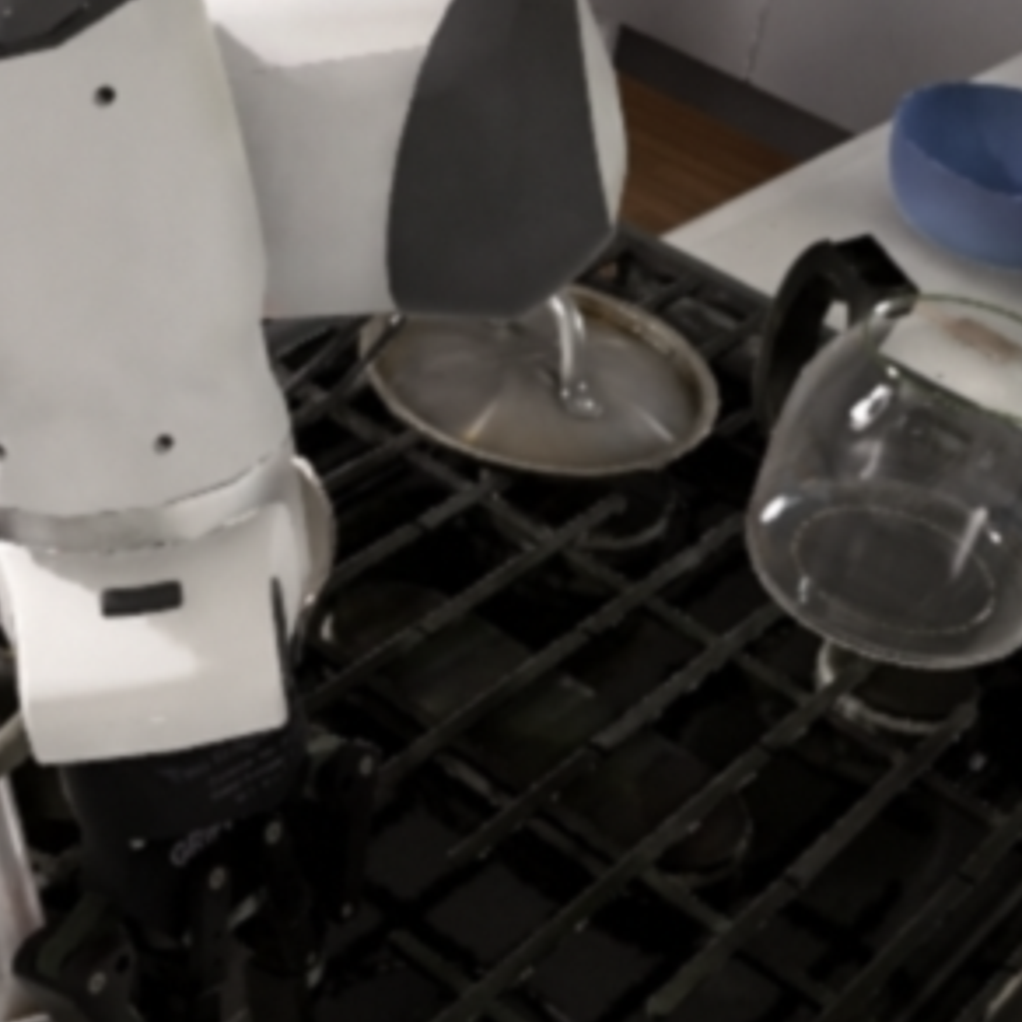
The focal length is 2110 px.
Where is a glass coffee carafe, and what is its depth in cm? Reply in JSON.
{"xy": [918, 512], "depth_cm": 93.7}
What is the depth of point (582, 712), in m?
0.994
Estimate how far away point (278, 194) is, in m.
0.569
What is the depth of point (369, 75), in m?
0.560
